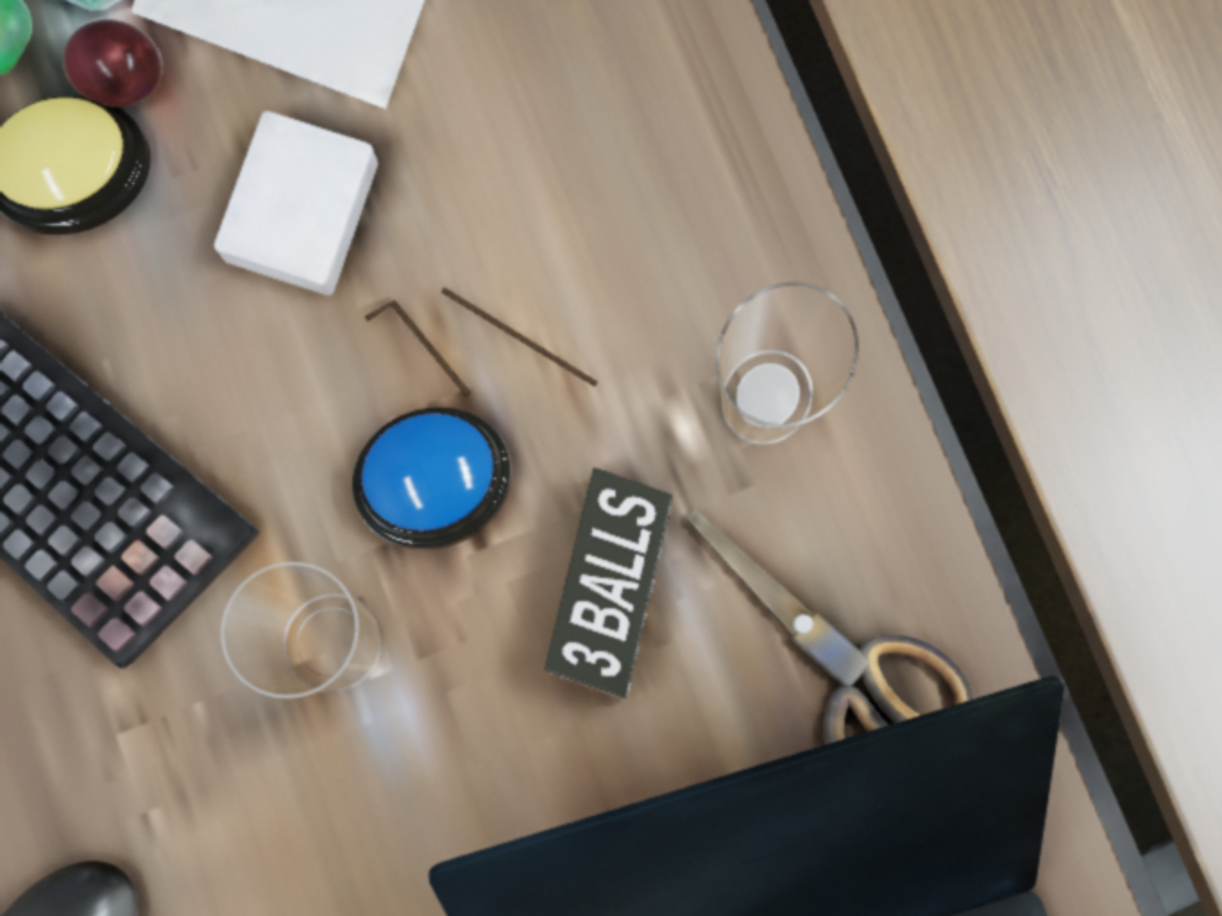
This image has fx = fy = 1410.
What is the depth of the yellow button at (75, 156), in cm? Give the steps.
Physical size ≈ 8.2 cm
Endpoints: (75, 96), (75, 232)
Apparent size = 232 − 96 = 136 px
Distance = focal length × physical size ÷ apparent size = 1410 × 8.2 ÷ 136 = 85.0 cm
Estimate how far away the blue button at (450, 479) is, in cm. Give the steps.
Physical size ≈ 9.4 cm
Endpoints: (352, 479), (511, 479)
Apparent size = 511 − 352 = 159 px
Distance = focal length × physical size ÷ apparent size = 1410 × 9.4 ÷ 159 = 83.4 cm
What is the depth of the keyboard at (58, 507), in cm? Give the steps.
Physical size ≈ 10.7 cm
Endpoints: (9, 566), (130, 422)
Apparent size = √((130 − 9)² + (566 − 422)²) = 188 px
Distance = focal length × physical size ÷ apparent size = 1410 × 10.7 ÷ 188 = 80.2 cm
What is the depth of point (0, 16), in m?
0.841
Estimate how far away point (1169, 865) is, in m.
1.617
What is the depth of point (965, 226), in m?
0.851
